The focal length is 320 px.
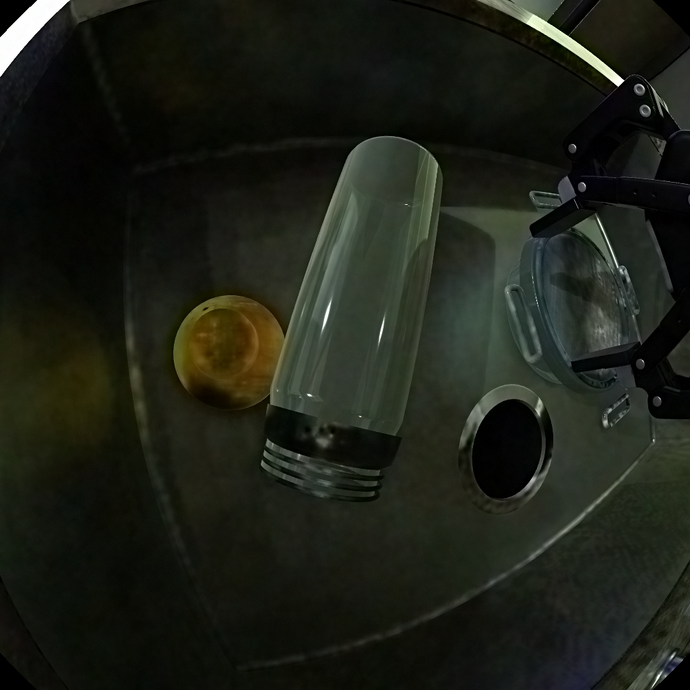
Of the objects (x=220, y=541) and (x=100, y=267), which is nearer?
(x=100, y=267)

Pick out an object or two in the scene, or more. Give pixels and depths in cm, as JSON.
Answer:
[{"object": "bottle", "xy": [376, 224], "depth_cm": 14.7}]

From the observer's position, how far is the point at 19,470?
5.3cm

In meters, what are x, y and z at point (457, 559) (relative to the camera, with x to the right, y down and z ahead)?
(0.084, 0.161, 0.191)

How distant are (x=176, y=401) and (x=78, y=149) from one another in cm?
15.5

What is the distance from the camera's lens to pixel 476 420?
21.4cm

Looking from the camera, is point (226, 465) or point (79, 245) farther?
point (226, 465)

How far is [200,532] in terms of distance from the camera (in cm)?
15.7

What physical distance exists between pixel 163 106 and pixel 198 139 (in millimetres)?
44

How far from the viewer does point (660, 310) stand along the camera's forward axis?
251 mm

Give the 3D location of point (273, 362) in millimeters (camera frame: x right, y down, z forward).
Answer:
(-38, 10, 167)

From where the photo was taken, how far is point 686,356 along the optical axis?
0.220 metres

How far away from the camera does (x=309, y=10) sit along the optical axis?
0.350ft

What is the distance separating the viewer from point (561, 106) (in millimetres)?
194

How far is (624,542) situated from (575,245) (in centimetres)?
25.4

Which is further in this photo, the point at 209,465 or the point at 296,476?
the point at 209,465

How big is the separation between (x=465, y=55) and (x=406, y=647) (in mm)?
415

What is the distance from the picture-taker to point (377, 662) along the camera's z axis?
13.5cm
